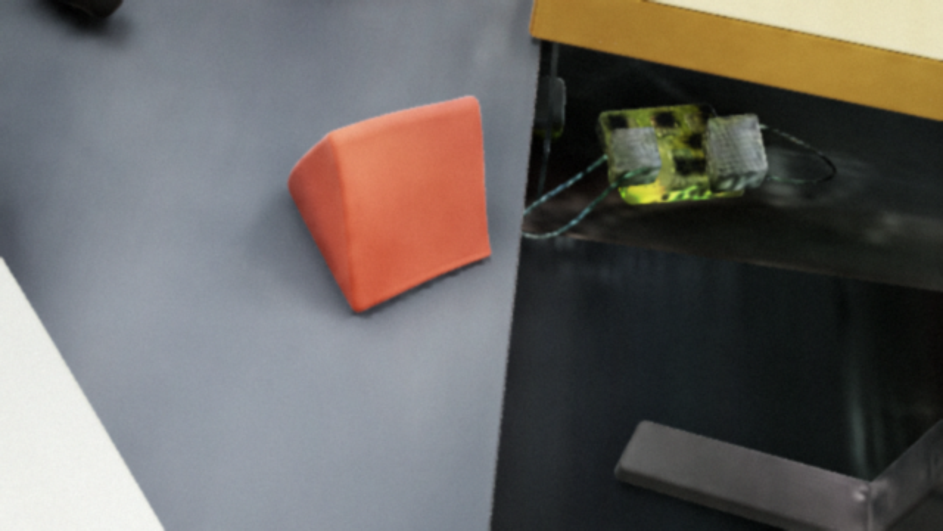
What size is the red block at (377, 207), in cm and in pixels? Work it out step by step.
Physical size ≈ 5.2 cm
Endpoints: (312, 236), (482, 161)
Apparent size = √((482 − 312)² + (236 − 161)²) = 186 px
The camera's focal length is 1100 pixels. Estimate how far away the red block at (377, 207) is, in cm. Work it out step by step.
Depth = focal length × physical size ÷ apparent size = 1100 × 5.2 ÷ 186 = 30.8 cm
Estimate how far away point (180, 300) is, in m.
0.301
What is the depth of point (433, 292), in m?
0.309
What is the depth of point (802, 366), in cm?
114.5
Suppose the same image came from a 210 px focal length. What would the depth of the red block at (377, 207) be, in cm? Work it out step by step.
Depth = focal length × physical size ÷ apparent size = 210 × 5.2 ÷ 186 = 5.9 cm
